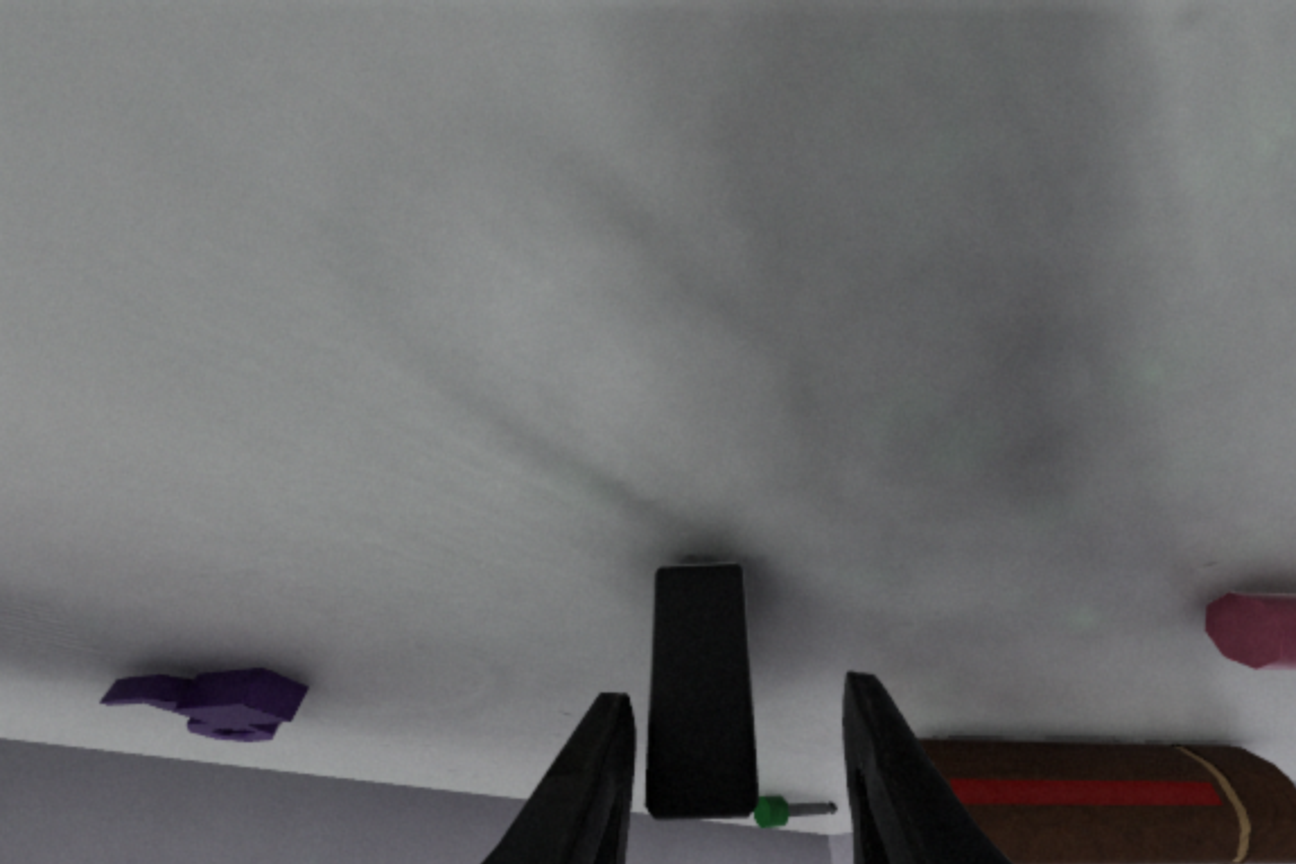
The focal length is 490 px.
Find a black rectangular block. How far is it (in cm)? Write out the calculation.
Pixel: (698, 664)
Opposite edges: (648, 691), (751, 691)
Size in pixels = 751 − 648 = 103 px
Actual size ≈ 1.8 cm
Depth = focal length × actual size ÷ size in pixels = 490 × 1.8 ÷ 103 = 8.6 cm
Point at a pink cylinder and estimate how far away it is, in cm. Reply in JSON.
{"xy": [1274, 644], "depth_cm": 11.0}
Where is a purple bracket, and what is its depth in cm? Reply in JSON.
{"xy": [260, 707], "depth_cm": 14.1}
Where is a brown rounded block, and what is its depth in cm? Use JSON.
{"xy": [1276, 838], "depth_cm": 20.3}
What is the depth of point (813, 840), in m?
0.524
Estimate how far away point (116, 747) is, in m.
0.206
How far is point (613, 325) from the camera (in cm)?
6.3
